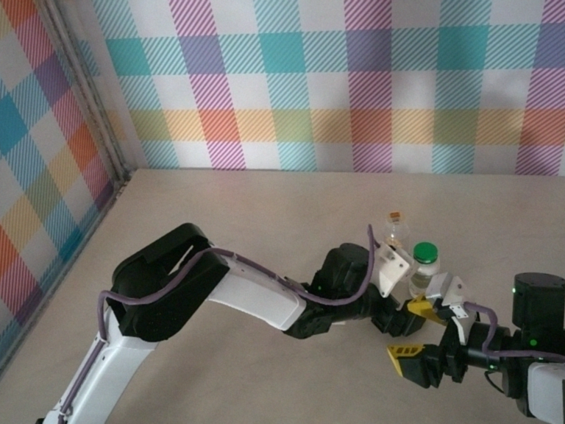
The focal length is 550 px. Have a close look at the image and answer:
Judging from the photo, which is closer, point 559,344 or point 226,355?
point 559,344

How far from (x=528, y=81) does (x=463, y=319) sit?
0.59m

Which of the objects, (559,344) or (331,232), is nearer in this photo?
(559,344)

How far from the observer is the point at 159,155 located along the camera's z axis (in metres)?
1.37

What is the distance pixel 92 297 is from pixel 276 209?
420 mm

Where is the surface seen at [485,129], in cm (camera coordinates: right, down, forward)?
(42.2, -17.0, 113.2)

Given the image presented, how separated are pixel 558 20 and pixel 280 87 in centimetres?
53.8

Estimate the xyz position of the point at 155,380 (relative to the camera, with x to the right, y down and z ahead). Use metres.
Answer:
(-0.214, 0.283, 0.923)

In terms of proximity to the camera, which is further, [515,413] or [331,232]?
[331,232]

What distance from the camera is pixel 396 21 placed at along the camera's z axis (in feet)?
3.36

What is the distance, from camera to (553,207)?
1.10 metres

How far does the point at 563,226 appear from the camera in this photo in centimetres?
105.7

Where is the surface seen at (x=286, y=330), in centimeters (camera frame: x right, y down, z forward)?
(0.6, 16.8, 77.6)

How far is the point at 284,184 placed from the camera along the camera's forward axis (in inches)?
50.00

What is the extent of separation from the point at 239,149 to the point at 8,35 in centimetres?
52.6

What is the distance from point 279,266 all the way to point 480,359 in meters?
0.48

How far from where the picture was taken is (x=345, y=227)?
44.70 inches

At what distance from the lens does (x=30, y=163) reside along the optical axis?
1120 mm

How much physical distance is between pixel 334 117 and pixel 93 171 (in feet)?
1.97

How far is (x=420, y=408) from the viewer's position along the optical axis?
2.702 ft

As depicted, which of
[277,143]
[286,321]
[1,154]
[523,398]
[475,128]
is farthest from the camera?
[277,143]

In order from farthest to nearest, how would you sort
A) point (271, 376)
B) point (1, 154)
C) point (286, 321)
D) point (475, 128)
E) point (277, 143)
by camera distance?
point (277, 143) > point (475, 128) > point (1, 154) > point (271, 376) > point (286, 321)

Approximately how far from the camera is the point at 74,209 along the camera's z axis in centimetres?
127.0
